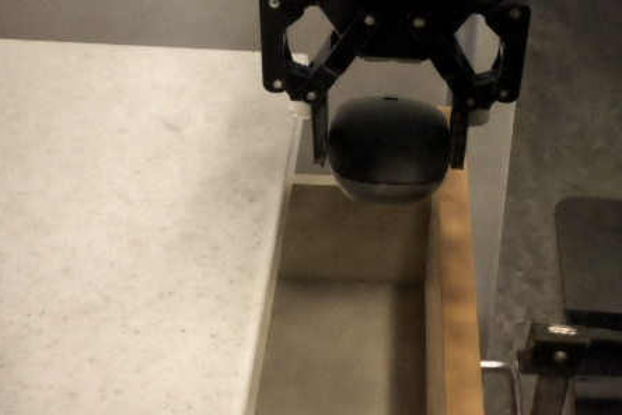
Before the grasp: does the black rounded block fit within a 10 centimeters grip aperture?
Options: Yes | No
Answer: Yes
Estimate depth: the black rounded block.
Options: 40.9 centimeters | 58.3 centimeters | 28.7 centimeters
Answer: 58.3 centimeters
